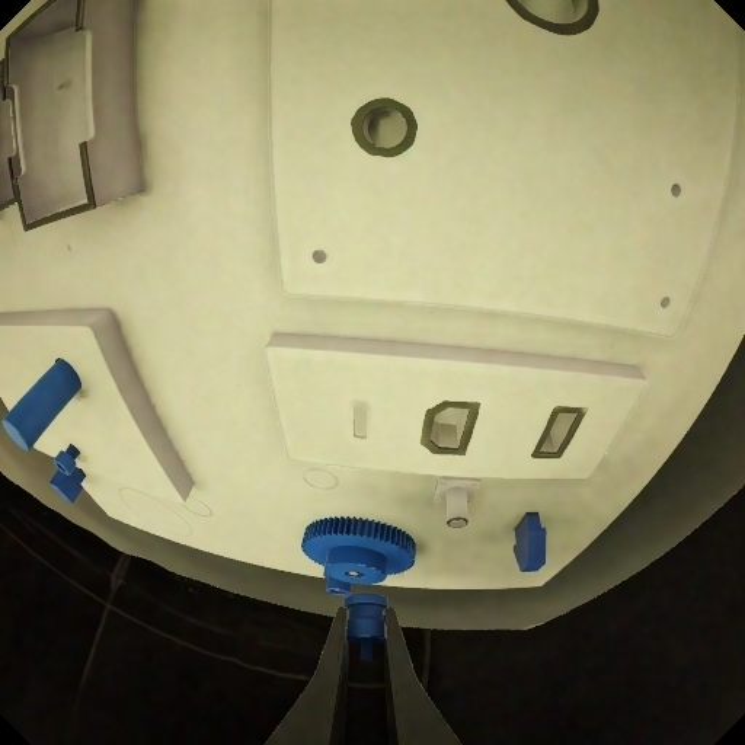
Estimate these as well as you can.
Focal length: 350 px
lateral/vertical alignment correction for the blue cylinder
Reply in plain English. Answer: You'd go 12.0 centimetres left and 7.5 centimetres up.
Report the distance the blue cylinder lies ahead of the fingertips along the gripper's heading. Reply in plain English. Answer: 1.8 centimetres from the fingertips.
